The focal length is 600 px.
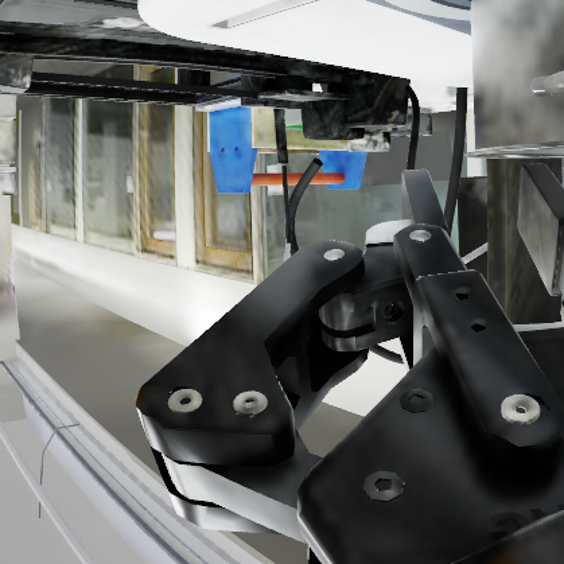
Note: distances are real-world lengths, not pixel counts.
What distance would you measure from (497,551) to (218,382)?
54mm

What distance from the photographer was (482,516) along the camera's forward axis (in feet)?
0.222

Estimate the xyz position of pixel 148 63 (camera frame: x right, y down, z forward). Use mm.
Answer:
(-97, -148, 396)

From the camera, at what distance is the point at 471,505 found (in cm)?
6.9

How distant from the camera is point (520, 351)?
82 millimetres

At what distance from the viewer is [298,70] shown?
0.457 metres

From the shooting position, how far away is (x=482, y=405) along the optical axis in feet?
0.246

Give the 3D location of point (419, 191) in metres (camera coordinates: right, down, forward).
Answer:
(0.035, -0.023, 0.149)

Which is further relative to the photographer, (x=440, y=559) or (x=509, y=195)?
(x=509, y=195)

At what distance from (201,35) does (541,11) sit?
159 mm

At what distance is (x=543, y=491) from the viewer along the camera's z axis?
0.225 ft

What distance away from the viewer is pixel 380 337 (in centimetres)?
12.8

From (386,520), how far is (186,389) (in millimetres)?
36

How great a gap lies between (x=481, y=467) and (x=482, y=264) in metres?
0.788

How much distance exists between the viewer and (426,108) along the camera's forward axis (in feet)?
2.800

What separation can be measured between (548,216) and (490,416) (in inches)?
3.12

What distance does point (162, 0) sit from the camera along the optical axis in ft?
0.611

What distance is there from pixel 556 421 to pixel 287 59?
431 mm

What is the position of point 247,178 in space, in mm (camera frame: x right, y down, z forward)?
(-49, -142, 826)
